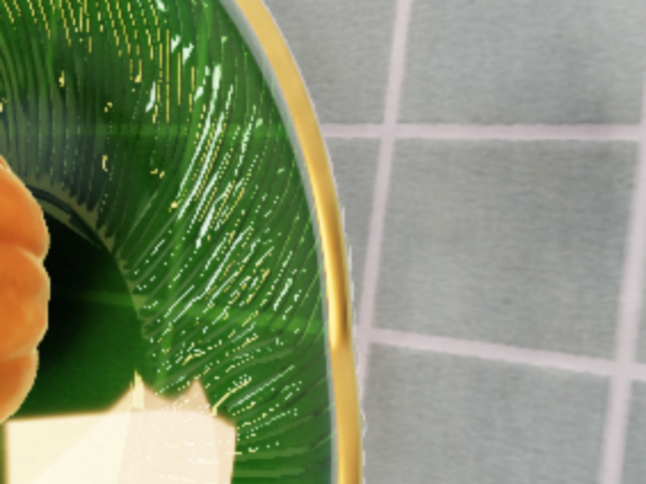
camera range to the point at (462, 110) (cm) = 17.0
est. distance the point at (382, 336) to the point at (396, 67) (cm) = 5.2
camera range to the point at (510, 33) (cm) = 16.7
